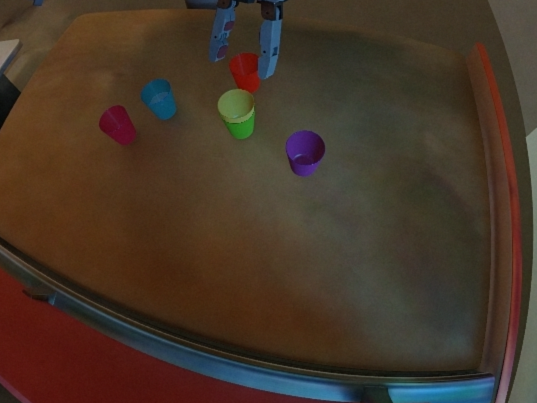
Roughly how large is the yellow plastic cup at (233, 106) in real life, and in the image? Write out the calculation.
True span ≈ 8.1 cm
Opposite edges: (217, 106), (254, 106)
Apparent span = 254 - 217 = 37 px
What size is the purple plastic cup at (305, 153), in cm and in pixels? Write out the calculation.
True span ≈ 9.7 cm
Opposite edges: (305, 130), (305, 176)
Apparent span = 176 - 130 = 46 px
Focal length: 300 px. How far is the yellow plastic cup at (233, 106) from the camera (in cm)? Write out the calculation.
Depth = focal length · true span / apparent span = 300 · 8.1 / 37 = 65.7 cm
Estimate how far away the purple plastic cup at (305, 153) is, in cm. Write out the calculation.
Depth = focal length · true span / apparent span = 300 · 9.7 / 46 = 63.3 cm
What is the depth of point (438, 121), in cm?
70.0
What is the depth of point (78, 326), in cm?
39.3
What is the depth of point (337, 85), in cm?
75.2
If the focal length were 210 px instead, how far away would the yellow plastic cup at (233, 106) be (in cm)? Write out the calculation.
Depth = focal length · true span / apparent span = 210 · 8.1 / 37 = 46.0 cm
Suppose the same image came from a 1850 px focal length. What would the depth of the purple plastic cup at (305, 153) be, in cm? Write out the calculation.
Depth = focal length · true span / apparent span = 1850 · 9.7 / 46 = 390.1 cm
